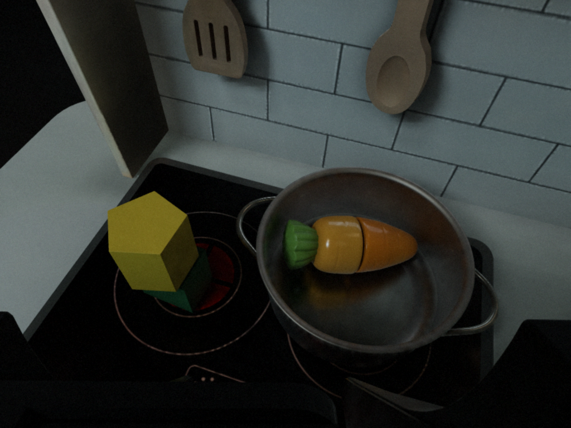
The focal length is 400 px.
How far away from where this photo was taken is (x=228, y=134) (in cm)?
34.3

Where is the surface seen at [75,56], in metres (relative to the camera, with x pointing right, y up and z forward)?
(-0.123, 0.093, 0.235)

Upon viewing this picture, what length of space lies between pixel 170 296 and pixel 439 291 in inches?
6.64

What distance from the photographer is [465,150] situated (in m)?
0.282

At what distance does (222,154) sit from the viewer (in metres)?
0.346

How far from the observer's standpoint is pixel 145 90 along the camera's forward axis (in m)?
0.311

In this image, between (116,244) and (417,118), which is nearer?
(116,244)

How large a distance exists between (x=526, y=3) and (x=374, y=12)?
0.076 m

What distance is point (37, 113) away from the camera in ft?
3.967

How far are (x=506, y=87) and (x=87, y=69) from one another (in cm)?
25.5

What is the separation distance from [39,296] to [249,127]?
0.194 meters

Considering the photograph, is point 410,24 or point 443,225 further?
point 443,225

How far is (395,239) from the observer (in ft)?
0.837

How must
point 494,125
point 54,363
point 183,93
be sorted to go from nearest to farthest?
point 54,363 < point 494,125 < point 183,93

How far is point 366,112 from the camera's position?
0.284 metres

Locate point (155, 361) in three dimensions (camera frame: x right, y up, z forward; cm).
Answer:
(-7.7, -8.7, 23.6)

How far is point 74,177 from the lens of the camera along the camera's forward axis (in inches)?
12.82
